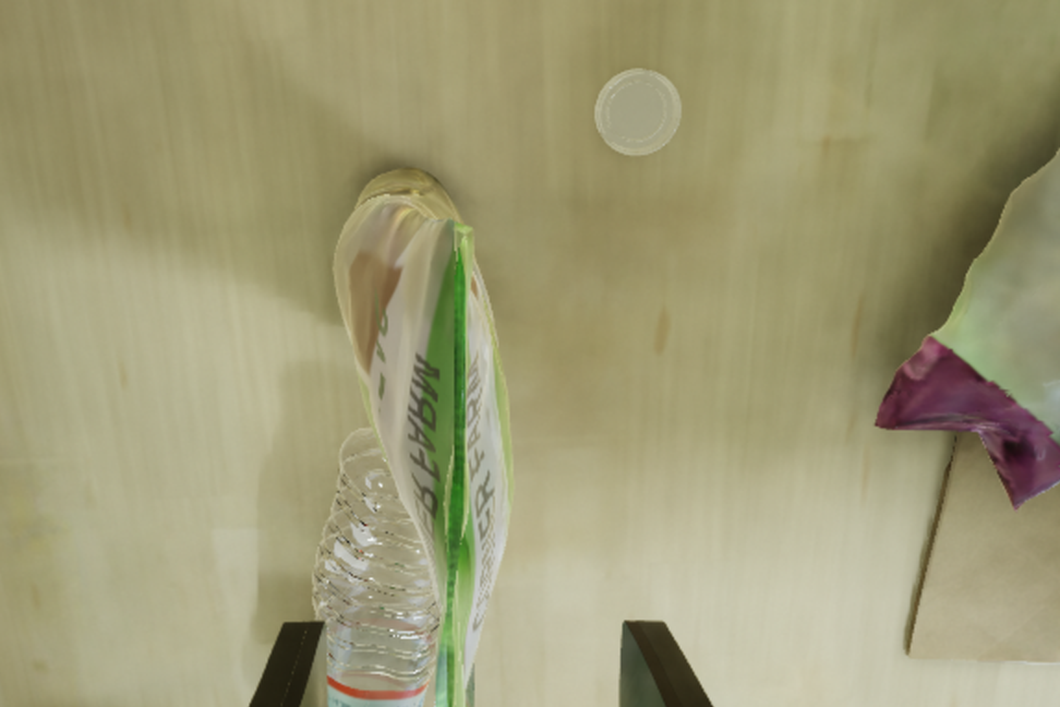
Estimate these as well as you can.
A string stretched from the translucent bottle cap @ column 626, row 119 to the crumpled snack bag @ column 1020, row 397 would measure 164 mm.
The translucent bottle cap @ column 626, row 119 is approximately 29 mm in width.
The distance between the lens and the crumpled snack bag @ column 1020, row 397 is 330 mm.
